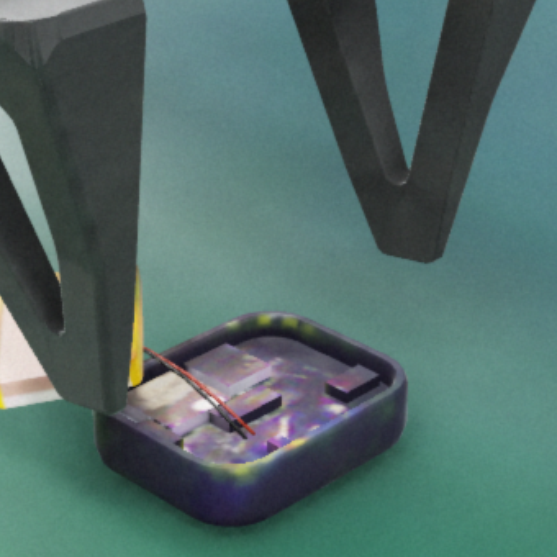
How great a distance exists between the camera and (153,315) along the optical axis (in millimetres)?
412

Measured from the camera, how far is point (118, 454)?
351mm

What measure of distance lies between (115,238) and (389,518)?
78 millimetres

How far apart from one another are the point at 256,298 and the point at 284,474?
0.276 feet

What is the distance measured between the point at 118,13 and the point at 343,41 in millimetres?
101

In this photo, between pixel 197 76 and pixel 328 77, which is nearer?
pixel 328 77

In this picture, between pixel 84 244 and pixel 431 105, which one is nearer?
pixel 84 244

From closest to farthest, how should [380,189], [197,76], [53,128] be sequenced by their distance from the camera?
[53,128] → [380,189] → [197,76]

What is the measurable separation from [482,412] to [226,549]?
0.065m

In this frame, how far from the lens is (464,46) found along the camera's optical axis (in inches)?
13.71

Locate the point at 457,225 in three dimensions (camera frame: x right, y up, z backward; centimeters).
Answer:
(4.0, 1.2, -44.9)

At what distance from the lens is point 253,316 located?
0.381 meters

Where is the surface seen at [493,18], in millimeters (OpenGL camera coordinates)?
(37, 44, -343)

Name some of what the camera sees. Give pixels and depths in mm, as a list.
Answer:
- black circuit board case (280, 441): 345 mm

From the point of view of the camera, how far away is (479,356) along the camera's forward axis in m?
0.396

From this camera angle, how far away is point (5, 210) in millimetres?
323

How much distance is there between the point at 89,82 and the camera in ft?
0.917

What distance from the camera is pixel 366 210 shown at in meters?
0.379
